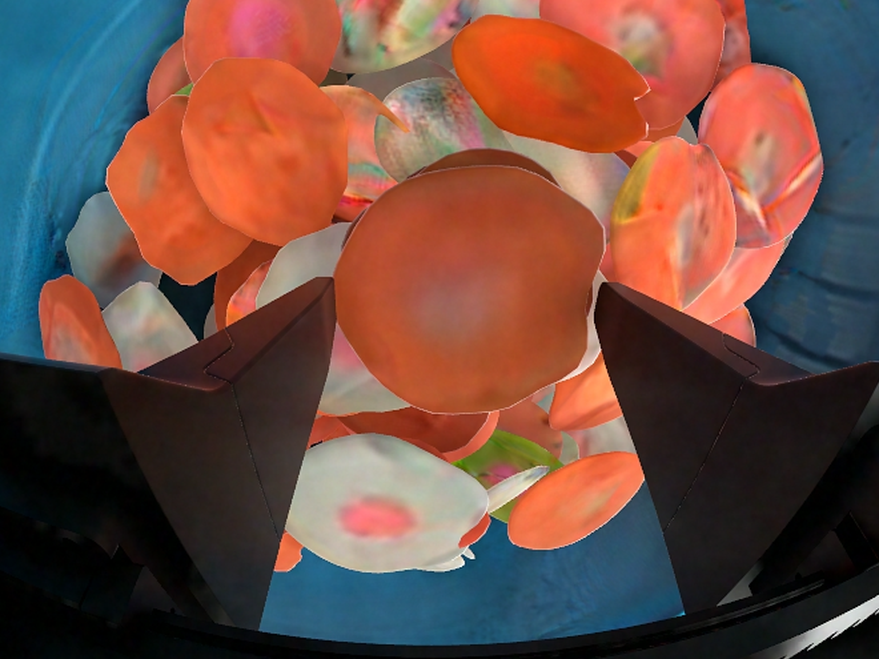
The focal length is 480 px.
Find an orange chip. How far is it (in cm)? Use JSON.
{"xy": [474, 260], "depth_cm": 10.2}
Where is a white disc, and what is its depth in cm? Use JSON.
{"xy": [390, 482], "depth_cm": 12.8}
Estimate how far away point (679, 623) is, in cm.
3.6
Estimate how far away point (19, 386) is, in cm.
3.4
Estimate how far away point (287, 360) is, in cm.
7.6
